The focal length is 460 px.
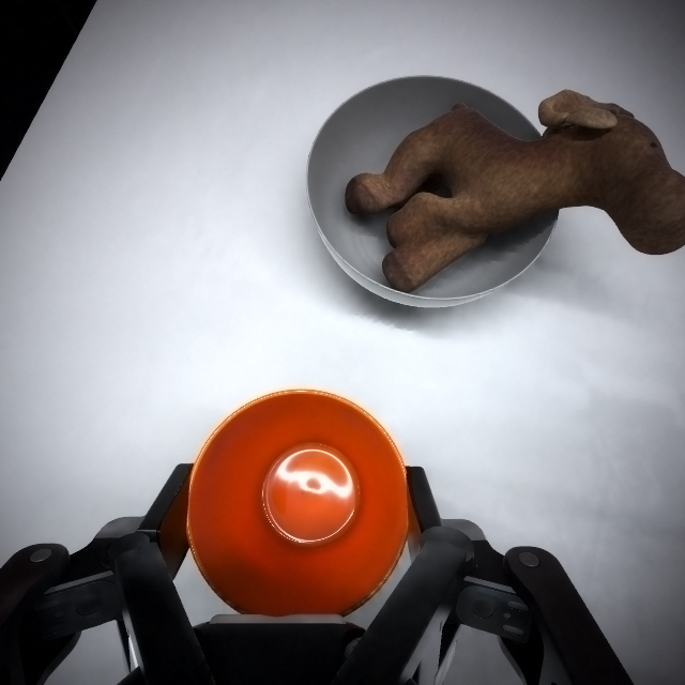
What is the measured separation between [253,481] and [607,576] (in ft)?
0.83

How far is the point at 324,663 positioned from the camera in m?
0.09

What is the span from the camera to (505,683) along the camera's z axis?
28.8cm

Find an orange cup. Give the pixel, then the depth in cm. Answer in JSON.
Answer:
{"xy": [292, 498], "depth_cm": 23.1}

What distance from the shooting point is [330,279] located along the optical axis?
36.0cm

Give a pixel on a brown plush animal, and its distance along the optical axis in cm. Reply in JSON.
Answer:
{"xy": [620, 147], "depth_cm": 24.5}

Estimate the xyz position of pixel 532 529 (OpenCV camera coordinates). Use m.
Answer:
(0.130, 0.127, 0.313)

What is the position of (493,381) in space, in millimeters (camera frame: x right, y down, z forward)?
(112, 29, 341)

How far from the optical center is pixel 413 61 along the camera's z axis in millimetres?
420

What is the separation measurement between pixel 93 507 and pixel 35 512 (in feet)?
0.13

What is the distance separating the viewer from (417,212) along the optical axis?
31.0cm

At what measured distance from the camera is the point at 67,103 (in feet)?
1.31

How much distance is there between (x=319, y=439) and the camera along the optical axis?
0.771ft

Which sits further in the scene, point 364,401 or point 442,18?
point 442,18

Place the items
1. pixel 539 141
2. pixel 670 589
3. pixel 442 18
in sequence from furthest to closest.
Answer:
pixel 442 18, pixel 670 589, pixel 539 141

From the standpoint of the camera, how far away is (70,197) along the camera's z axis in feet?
1.23

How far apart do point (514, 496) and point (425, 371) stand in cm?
10.5

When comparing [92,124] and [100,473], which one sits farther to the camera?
[92,124]

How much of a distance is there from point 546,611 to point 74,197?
0.42 m
